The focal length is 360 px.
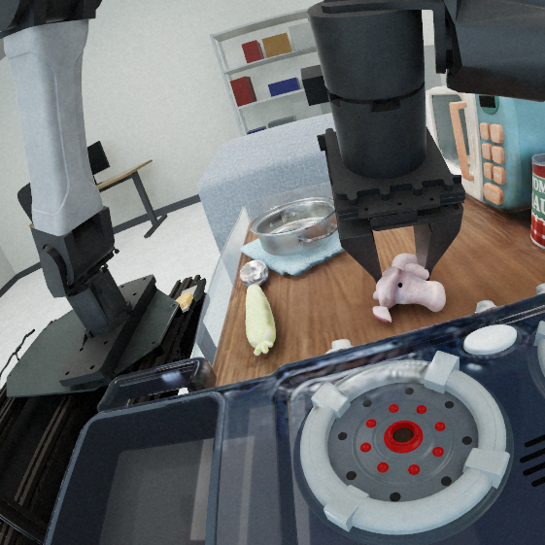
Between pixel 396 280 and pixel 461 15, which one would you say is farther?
pixel 396 280

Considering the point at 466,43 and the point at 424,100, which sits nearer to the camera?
the point at 466,43

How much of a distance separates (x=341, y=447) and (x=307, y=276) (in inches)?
8.98

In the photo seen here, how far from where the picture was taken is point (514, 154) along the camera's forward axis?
0.919 ft

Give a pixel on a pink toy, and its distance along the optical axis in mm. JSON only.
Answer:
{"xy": [426, 293], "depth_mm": 239}

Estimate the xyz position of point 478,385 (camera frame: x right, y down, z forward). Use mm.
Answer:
(85, 45, 125)

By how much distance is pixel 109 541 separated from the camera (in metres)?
0.144

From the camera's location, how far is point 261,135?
664 mm

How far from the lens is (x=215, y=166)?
2.157 ft

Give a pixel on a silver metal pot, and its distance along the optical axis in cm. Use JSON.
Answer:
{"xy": [294, 216], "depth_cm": 44.2}

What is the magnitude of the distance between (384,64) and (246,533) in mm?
210

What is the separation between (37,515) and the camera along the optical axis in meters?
0.263

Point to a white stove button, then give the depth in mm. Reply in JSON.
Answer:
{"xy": [475, 345], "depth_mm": 149}

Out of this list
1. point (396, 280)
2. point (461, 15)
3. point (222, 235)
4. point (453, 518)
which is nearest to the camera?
point (453, 518)

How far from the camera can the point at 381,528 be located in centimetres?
9.1

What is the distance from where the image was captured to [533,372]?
0.125 m

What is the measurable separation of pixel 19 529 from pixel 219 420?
0.266 meters

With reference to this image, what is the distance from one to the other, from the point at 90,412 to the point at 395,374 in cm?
39.7

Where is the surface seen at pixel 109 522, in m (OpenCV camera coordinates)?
(-0.099, 0.137, 0.155)

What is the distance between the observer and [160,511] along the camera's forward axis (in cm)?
15.5
